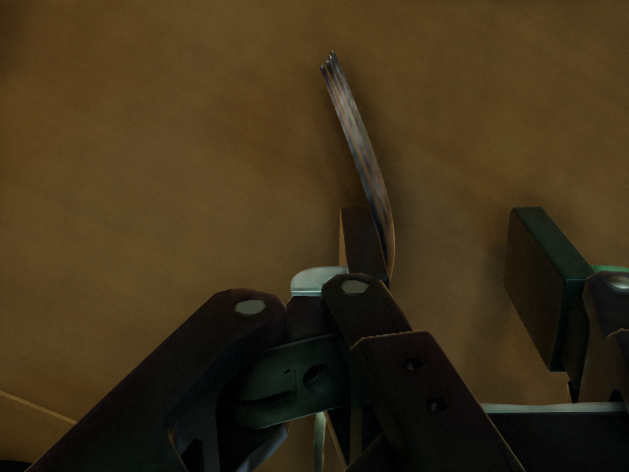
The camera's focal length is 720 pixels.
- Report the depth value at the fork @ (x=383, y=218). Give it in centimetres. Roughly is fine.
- From where the picture was taken, the fork @ (x=383, y=218) is about 16 cm away.
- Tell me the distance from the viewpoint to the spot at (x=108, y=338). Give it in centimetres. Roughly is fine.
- The spot at (x=108, y=338) lies at roughly 20 cm from the camera.
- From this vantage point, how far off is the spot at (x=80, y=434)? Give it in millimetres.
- The estimated depth of the spot at (x=80, y=434) from the camera is 92 mm.
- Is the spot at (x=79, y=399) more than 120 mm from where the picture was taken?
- Yep.
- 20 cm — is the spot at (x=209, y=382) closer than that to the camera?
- Yep.
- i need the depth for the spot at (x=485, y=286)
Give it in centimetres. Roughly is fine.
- The distance between the lens and the spot at (x=485, y=286) is 19 cm.
